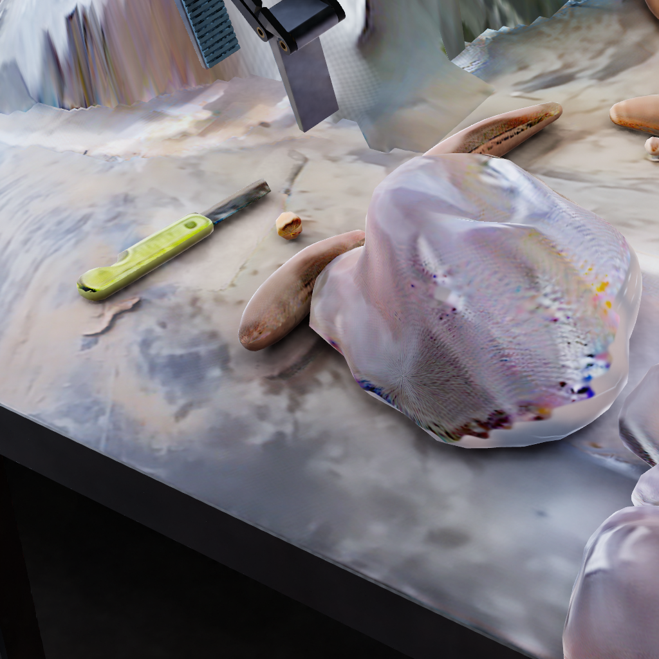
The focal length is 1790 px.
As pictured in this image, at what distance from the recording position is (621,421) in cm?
85.5

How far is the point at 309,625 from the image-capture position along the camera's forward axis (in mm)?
1861

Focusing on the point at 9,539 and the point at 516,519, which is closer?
the point at 516,519

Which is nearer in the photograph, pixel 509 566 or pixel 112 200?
pixel 509 566

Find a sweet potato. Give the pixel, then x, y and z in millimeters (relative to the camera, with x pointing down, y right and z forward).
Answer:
(287, 302), at (-15, -23, 954)

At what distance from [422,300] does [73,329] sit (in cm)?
20.9

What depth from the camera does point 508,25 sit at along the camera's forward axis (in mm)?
1239

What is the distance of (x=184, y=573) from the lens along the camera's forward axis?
1.931 meters

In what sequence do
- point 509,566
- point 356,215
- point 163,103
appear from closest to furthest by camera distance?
1. point 509,566
2. point 356,215
3. point 163,103

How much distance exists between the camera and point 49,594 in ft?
6.287

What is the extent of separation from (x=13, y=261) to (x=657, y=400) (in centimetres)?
39.8

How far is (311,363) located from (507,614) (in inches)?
8.17

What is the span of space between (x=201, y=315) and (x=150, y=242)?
0.068 metres

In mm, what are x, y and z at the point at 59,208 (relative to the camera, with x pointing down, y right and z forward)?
(-73, -164, 1083)

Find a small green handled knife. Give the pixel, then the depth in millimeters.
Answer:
(194,231), 1039 millimeters

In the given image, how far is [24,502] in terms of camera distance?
2.035 m

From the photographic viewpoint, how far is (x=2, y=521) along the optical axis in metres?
1.207

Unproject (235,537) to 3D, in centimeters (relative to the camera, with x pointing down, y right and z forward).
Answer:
(10.1, -4.6, 86.8)

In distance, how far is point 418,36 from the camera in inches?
46.29
